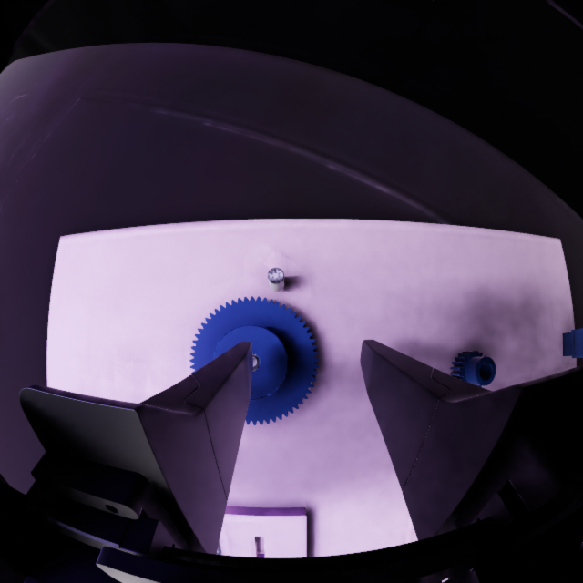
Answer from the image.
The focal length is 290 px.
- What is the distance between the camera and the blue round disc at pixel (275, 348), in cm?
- about 12.3 cm
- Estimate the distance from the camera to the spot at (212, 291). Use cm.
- about 14.9 cm
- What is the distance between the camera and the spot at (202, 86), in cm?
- about 18.9 cm
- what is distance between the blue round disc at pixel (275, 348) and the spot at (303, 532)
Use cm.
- about 10.4 cm
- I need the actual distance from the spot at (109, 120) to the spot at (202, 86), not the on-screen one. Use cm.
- about 8.6 cm
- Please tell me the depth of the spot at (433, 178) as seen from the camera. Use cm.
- about 17.4 cm
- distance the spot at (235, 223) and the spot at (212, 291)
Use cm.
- about 4.0 cm
